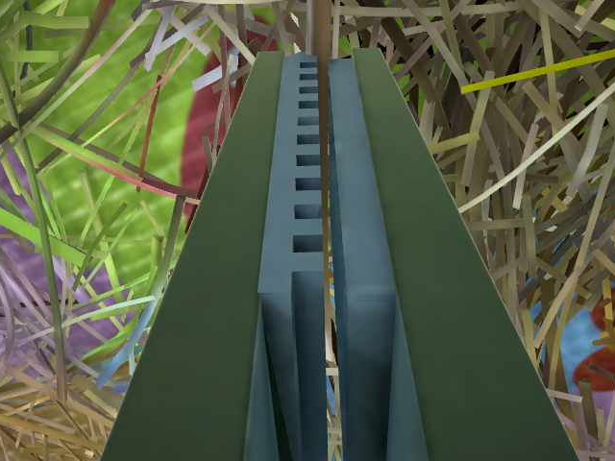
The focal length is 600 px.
Looking through the camera, the spot at pixel x=614, y=123 is about 17 cm away.
Between the spot at pixel x=380, y=211 and the spot at pixel x=466, y=41, the one more in the foreground is the spot at pixel x=380, y=211.
The segment joining the spot at pixel x=380, y=211 and the spot at pixel x=614, y=123 has a length of 15 cm.
The Euclidean distance from the spot at pixel x=585, y=239 to the spot at pixel x=33, y=455 measures 25 cm.
